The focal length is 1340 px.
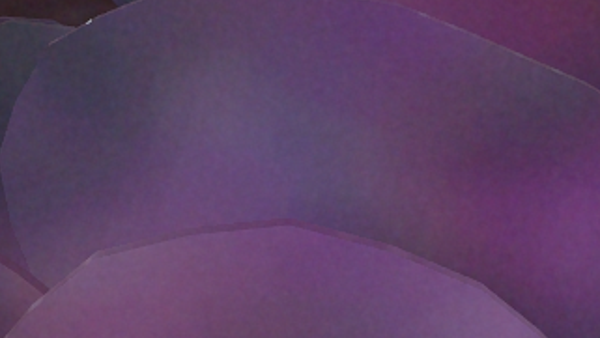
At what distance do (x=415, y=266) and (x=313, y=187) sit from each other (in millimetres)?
45

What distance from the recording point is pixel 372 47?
11.8 cm

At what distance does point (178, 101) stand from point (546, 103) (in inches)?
1.29

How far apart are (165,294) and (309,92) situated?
0.138 feet

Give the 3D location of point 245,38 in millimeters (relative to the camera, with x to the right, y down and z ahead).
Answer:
(-5, -11, 119)

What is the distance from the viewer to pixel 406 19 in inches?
4.54

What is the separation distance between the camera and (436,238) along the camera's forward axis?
12.6 cm

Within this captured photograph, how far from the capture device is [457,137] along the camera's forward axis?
4.77 inches

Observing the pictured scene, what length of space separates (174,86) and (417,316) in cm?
4.4

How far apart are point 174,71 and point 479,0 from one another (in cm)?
3.6

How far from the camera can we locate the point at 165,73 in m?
0.120

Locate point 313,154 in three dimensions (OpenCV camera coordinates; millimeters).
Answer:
(1, -1, 125)

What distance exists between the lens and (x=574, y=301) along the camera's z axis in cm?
12.5

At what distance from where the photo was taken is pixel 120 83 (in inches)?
4.72

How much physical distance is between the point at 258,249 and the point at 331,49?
0.041 meters

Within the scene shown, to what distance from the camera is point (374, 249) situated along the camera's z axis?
0.269 ft

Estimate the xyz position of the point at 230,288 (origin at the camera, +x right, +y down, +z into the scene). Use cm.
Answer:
(-0.4, 0.7, 8.3)

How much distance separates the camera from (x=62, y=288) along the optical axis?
82mm
